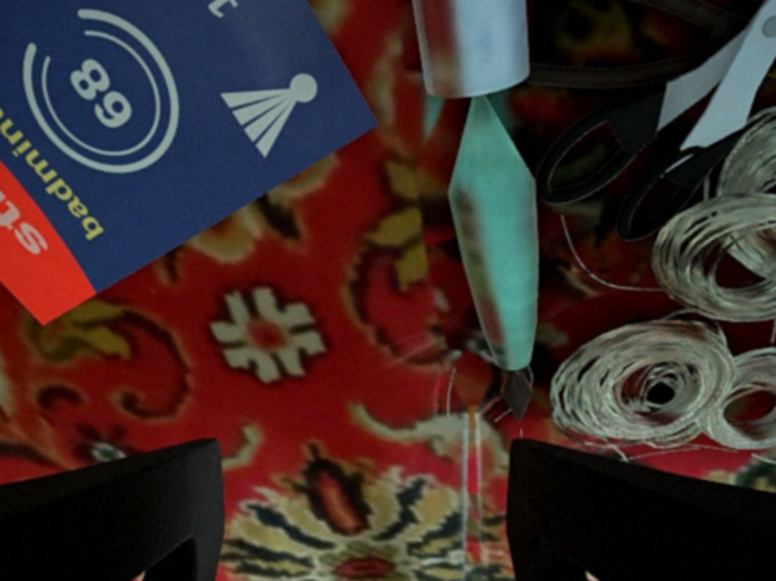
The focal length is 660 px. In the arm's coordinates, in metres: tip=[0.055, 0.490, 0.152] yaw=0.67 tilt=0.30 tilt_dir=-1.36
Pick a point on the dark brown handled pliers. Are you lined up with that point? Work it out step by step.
Dark brown handled pliers: pixel (694, 10)
Going straight down, the gripper lands at: (427, 141)
Offset right in the picture ~ 0.075 m
Offset up in the picture ~ 0.044 m
Picture right, in the arm's axes = (cos(yaw), sin(yaw)) = (cos(0.67), sin(0.67)) = (0.784, 0.621)
Picture up, in the arm's axes = (-sin(yaw), cos(yaw)) = (-0.621, 0.784)
Move = offset right * picture right + offset up * picture up = 0.075 * (0.784, 0.621) + 0.044 * (-0.621, 0.784) = (0.031, 0.081) m
New position = tip + move = (0.055, 0.490) + (0.031, 0.081) = (0.086, 0.571) m
Length of the move = sqrt(0.031**2 + 0.081**2) = 0.087 m
Lined up (within 0.02 m)? 0.087 >= 0.02, so no
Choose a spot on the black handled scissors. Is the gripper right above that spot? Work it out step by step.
Black handled scissors: pixel (650, 104)
Going straight down, the gripper lands at: (427, 141)
Offset right in the picture ~ 0.068 m
Offset up in the picture ~ 0.018 m
Picture right, in the arm's axes = (cos(yaw), sin(yaw)) = (cos(0.67), sin(0.67)) = (0.784, 0.621)
Picture up, in the arm's axes = (-sin(yaw), cos(yaw)) = (-0.621, 0.784)
Move = offset right * picture right + offset up * picture up = 0.068 * (0.784, 0.621) + 0.018 * (-0.621, 0.784) = (0.042, 0.056) m
New position = tip + move = (0.055, 0.490) + (0.042, 0.056) = (0.097, 0.546) m
Length of the move = sqrt(0.042**2 + 0.056**2) = 0.070 m
Lined up (within 0.02 m)? 0.070 >= 0.02, so no
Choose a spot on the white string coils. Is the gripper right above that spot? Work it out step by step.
White string coils: pixel (689, 398)
Going straight down, the gripper lands at: (427, 141)
Offset right in the picture ~ 0.103 m
Offset up in the picture ~ -0.089 m
Picture right, in the arm's axes = (cos(yaw), sin(yaw)) = (cos(0.67), sin(0.67)) = (0.784, 0.621)
Picture up, in the arm's axes = (-sin(yaw), cos(yaw)) = (-0.621, 0.784)
Move = offset right * picture right + offset up * picture up = 0.103 * (0.784, 0.621) + (-0.089) * (-0.621, 0.784) = (0.136, -0.006) m
New position = tip + move = (0.055, 0.490) + (0.136, -0.006) = (0.191, 0.484) m
Length of the move = sqrt(0.136**2 + (-0.006)**2) = 0.136 m
Lined up (within 0.02 m)? 0.136 >= 0.02, so no
